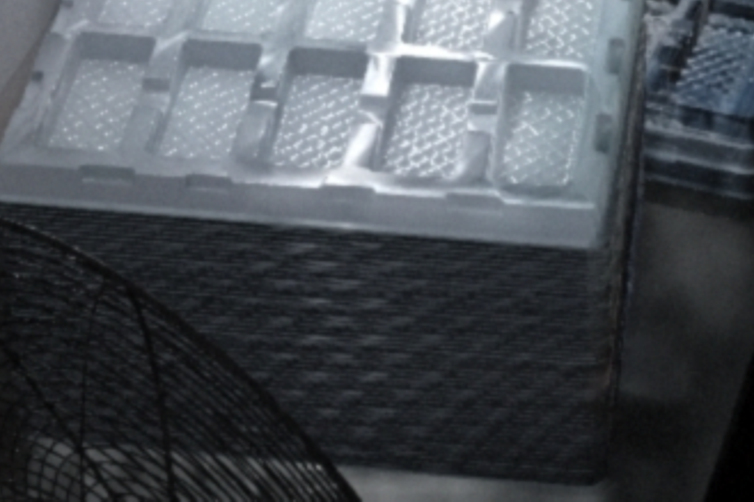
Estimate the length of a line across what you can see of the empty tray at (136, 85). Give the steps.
True span ≈ 52.8 cm
Edges: (41, 46), (632, 94)
Span in pixels = sqrt((632 - 41)^2 + (94 - 46)^2) = 593 px
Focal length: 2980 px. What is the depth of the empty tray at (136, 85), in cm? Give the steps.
Distance from the camera = focal length * true span / span in pixels = 2980 * 52.8 / 593 = 265.3 cm
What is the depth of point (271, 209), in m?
2.513
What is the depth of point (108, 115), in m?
2.623
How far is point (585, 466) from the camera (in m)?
2.626
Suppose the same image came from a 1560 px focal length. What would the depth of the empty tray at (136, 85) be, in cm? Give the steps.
Distance from the camera = focal length * true span / span in pixels = 1560 * 52.8 / 593 = 138.9 cm
